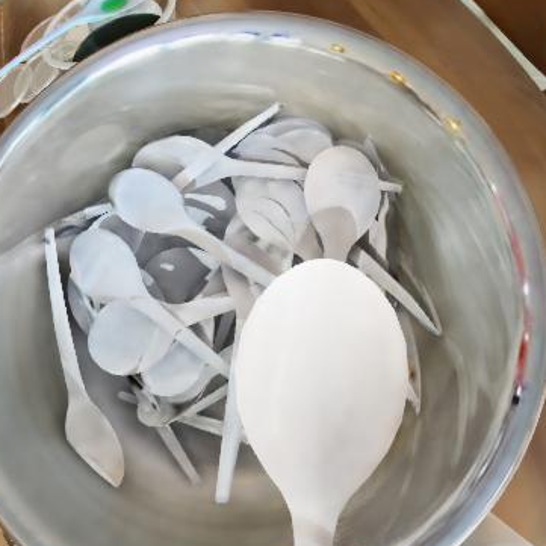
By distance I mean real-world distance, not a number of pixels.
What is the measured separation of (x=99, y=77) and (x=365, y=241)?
0.178 meters

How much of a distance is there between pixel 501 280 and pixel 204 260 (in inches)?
7.05

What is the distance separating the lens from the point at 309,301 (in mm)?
85

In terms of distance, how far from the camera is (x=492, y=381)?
5.75 inches

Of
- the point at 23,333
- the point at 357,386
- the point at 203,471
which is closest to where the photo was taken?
the point at 357,386

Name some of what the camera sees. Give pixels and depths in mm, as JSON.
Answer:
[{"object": "white spoon", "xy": [316, 433], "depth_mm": 85}]

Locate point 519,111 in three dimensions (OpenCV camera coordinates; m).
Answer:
(0.228, -0.162, 0.290)

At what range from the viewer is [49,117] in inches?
6.77

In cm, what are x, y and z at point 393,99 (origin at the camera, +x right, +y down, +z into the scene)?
(5.9, -9.0, 17.4)

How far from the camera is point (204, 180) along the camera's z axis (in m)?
0.222

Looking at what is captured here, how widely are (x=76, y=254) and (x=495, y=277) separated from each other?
23.3 cm

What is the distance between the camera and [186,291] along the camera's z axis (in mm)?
253

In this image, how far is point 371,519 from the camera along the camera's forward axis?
14.8 cm

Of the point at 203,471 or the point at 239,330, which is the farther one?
the point at 203,471

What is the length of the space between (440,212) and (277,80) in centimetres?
11.6

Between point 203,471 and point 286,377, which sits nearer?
point 286,377

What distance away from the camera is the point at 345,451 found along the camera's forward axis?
0.082m

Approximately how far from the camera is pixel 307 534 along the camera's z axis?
0.260 ft
